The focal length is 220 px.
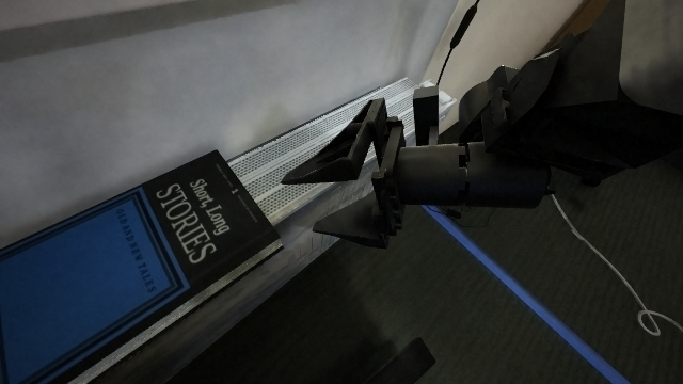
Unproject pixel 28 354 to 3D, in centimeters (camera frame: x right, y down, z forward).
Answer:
(-22.7, 11.8, 15.9)

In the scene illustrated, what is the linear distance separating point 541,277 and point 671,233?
2.744 feet

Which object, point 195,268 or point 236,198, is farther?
point 236,198

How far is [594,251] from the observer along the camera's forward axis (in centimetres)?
94.6

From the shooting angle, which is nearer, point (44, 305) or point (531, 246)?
point (44, 305)

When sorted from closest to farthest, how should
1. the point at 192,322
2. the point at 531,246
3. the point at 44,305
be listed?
the point at 44,305, the point at 192,322, the point at 531,246

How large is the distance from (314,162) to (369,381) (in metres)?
0.639

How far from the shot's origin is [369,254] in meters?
0.823

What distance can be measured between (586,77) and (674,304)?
152.9 centimetres

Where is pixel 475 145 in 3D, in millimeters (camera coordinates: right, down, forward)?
(110, -38, 180)

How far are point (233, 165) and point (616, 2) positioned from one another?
1.149 feet

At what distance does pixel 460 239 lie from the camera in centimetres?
89.9

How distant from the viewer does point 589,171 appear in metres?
0.141

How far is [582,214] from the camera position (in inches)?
40.99

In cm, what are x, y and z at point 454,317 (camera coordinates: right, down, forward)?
(38.6, 42.9, 75.1)

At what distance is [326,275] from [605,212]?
4.541 feet

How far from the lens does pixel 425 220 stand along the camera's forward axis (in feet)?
3.030

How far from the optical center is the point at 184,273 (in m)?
0.195

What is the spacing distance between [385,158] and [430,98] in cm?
9.6

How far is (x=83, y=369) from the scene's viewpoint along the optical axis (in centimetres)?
15.8

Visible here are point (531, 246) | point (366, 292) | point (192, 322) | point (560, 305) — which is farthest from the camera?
point (531, 246)

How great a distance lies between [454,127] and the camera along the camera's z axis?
1241 mm

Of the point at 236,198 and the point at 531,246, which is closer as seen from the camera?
the point at 236,198
